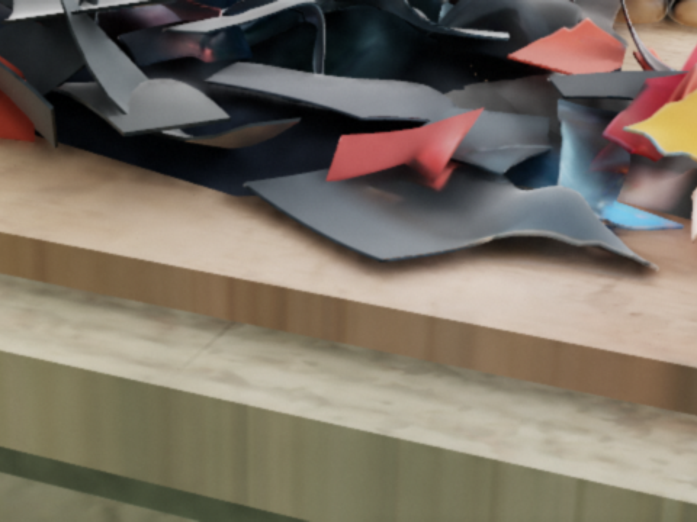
In terms of depth, which comes first from the camera: the yellow offcut at x=693, y=129 or the surface at x=498, y=355? The surface at x=498, y=355.
dist the yellow offcut at x=693, y=129 to the surface at x=498, y=355? 15.0 cm.
Check whether the distance from the camera to the dark grey scrap at x=397, y=206 exceeds 100 cm. No.
Could you figure out which of the surface at x=482, y=118 and the surface at x=453, y=480 is farther away? The surface at x=482, y=118.
